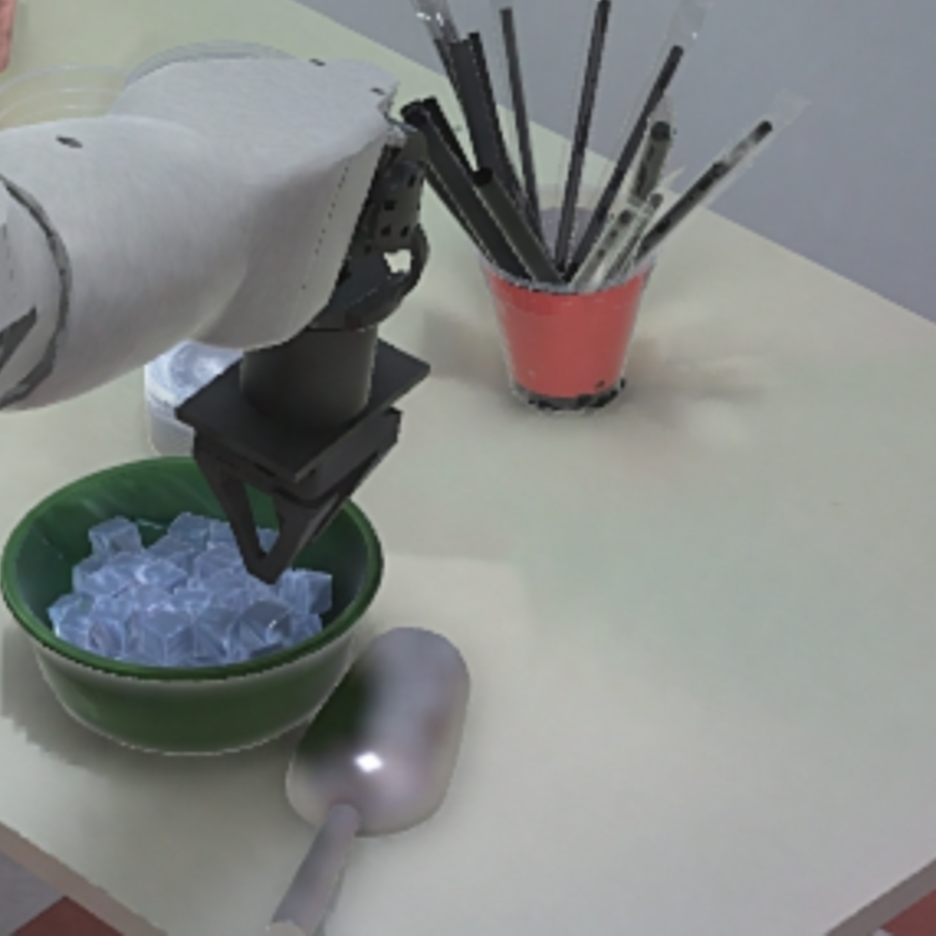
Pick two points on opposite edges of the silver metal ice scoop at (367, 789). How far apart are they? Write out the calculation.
True size ≈ 7.0 cm
Edge pixels: (289, 763), (436, 812)
Size in the image = √((436 - 289)² + (812 - 763)²) = 155 px
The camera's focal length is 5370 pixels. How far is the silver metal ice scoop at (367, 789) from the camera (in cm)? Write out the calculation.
Depth = focal length × true size / size in the image = 5370 × 7.0 / 155 = 242.5 cm
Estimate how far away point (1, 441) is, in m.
2.65
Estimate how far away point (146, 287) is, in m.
2.02
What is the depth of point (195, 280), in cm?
206.6
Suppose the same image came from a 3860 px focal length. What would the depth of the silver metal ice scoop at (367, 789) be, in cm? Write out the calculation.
Depth = focal length × true size / size in the image = 3860 × 7.0 / 155 = 174.3 cm
